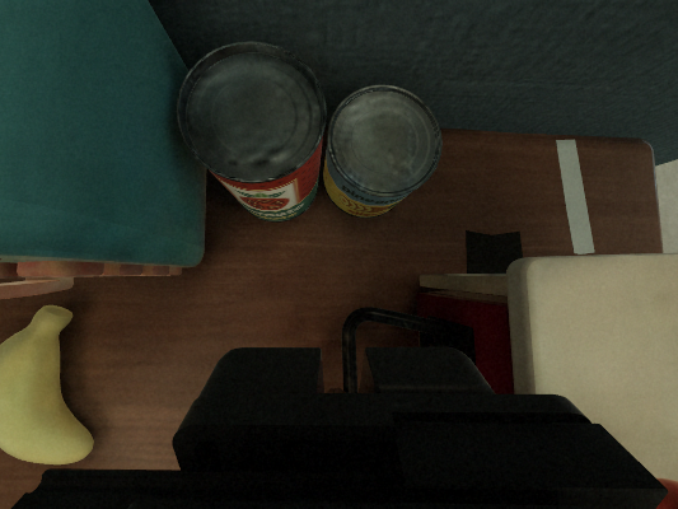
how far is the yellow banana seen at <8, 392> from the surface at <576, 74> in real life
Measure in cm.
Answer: Straight line: 37.4 cm.
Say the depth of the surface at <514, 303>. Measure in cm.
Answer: I'd say 9.5 cm.
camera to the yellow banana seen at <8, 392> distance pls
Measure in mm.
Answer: Somewhere near 126 mm.
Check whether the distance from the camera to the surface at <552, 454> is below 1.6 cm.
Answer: no
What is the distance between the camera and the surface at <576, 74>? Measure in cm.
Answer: Around 15.6 cm.
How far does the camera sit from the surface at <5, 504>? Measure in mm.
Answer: Approximately 145 mm.
